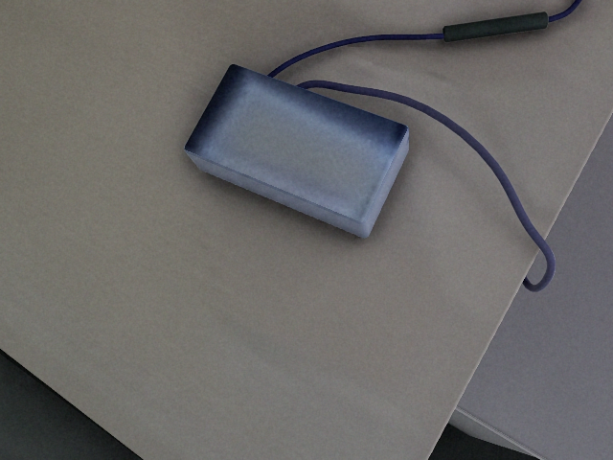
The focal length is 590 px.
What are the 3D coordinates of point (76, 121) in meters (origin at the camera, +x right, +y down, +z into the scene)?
(-0.144, -0.068, 0.369)

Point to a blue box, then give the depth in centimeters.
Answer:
(351, 154), 30.1 centimeters

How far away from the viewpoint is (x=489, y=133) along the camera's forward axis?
1.063 feet

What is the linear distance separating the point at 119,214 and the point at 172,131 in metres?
0.059

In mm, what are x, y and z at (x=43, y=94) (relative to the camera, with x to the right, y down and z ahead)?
(-169, -87, 379)

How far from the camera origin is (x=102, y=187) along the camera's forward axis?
1.155 feet

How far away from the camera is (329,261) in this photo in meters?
0.317

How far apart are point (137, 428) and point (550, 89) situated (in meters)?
0.287

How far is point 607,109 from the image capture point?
31.8cm

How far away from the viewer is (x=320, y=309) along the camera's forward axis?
310 millimetres

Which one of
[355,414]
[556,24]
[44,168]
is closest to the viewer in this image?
[355,414]

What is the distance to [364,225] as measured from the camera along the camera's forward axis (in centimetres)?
29.5

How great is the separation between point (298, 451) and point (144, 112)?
217mm

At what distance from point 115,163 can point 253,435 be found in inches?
7.02

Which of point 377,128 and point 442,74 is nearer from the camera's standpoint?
point 377,128

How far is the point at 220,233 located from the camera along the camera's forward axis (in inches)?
13.05

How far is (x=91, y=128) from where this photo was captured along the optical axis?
366 millimetres

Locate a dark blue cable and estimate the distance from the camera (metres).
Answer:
(537,24), 0.331 metres

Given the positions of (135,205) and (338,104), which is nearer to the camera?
(338,104)
